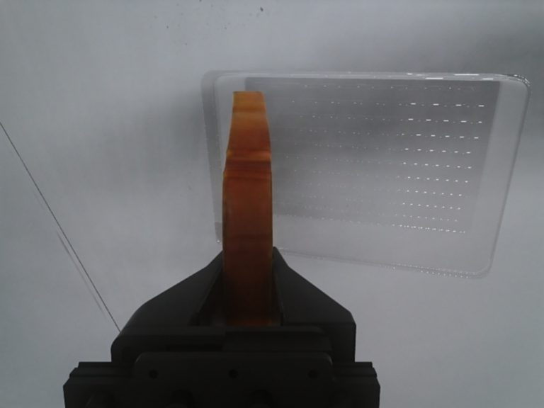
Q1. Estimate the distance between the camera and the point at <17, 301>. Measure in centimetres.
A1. 52.6

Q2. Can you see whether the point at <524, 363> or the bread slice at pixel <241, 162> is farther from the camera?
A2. point at <524, 363>

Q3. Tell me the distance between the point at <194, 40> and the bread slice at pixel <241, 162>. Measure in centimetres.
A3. 18.4

